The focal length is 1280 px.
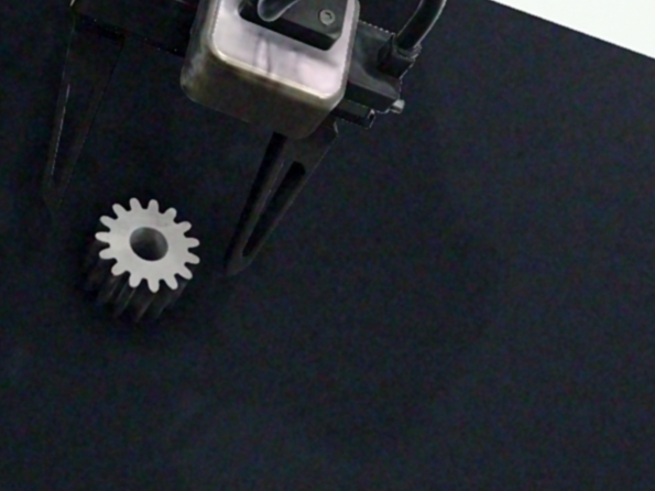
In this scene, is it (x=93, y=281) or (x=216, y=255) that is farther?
(x=216, y=255)

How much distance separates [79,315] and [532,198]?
24.1 cm

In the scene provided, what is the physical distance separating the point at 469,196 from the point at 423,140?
35 millimetres

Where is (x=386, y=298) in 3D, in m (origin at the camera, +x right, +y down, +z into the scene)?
(0.026, 0.023, 0.556)

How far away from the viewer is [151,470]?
47.0 centimetres

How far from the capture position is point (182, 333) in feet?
1.658

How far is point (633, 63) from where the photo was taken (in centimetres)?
71.0

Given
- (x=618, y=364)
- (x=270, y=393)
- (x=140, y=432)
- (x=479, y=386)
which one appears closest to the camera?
(x=140, y=432)

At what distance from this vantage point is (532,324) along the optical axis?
1.909ft

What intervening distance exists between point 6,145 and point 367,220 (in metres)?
0.162

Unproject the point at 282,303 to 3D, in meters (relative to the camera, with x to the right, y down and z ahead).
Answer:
(-0.019, 0.024, 0.532)

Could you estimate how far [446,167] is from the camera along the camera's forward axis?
0.611 m

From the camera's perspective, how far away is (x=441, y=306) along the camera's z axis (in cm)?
56.6

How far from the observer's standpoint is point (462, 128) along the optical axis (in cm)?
62.9

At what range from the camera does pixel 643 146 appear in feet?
2.220

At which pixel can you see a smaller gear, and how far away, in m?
[159,271], 0.485 m

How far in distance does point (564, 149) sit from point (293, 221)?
169mm
